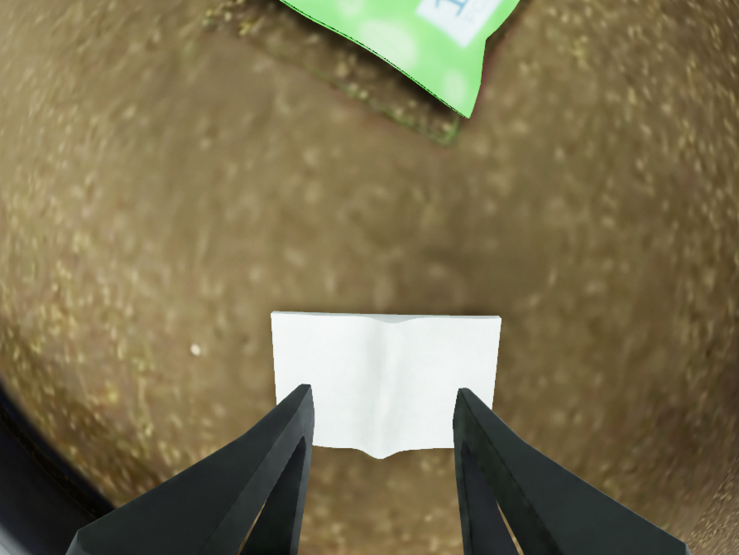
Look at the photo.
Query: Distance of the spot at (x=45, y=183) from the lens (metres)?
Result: 0.126 m.
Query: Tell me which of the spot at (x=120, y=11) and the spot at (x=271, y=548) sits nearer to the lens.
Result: The spot at (x=271, y=548).
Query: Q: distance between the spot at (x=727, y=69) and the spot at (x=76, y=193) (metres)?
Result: 0.286 m.
